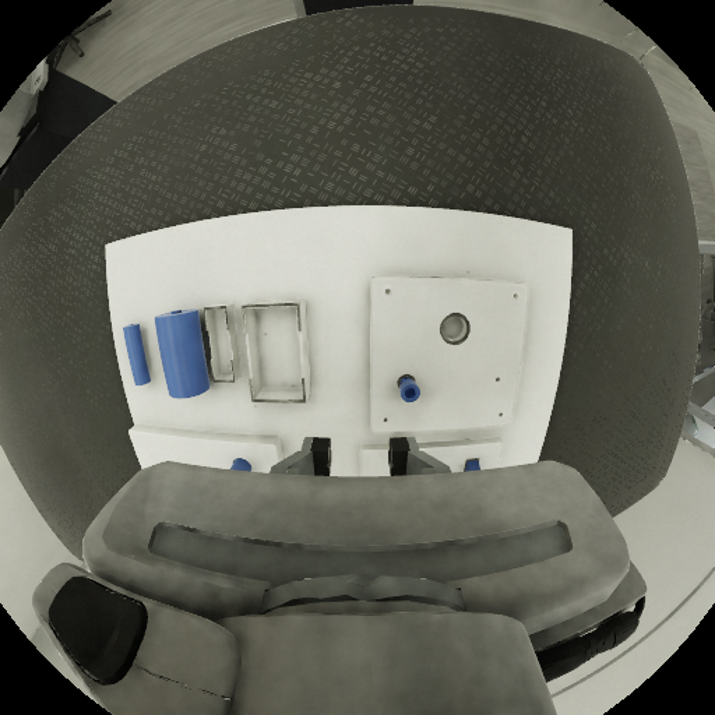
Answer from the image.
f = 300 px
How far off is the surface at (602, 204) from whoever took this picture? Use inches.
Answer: 6.8 inches.
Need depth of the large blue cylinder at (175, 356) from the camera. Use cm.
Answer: It's 17.2 centimetres away.
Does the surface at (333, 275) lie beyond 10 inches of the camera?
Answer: nope
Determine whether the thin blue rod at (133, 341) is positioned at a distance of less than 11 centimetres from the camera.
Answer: nope
